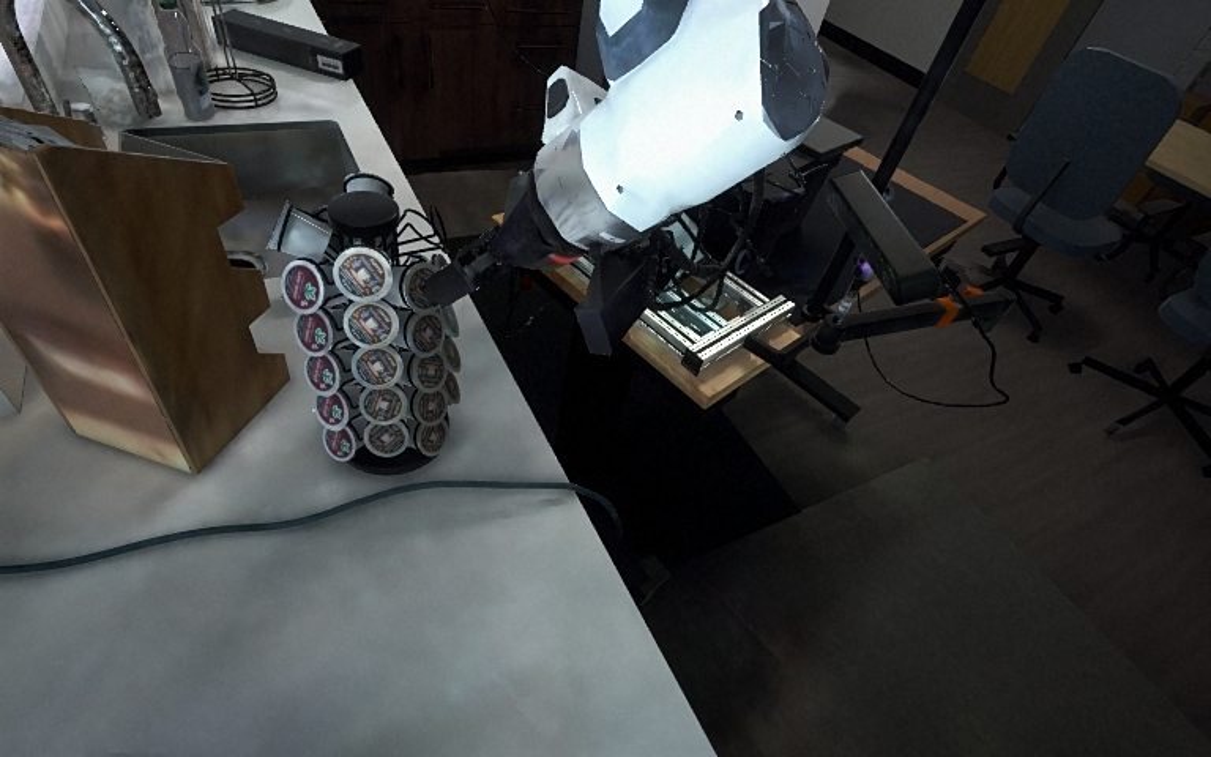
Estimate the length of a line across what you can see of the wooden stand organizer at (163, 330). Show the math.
Actual size ≈ 35.5 cm
Edge pixels: (145, 138), (145, 456)
Size in pixels = 456 - 138 = 318 px
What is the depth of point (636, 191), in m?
0.38
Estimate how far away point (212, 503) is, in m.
0.71
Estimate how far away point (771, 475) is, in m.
1.99
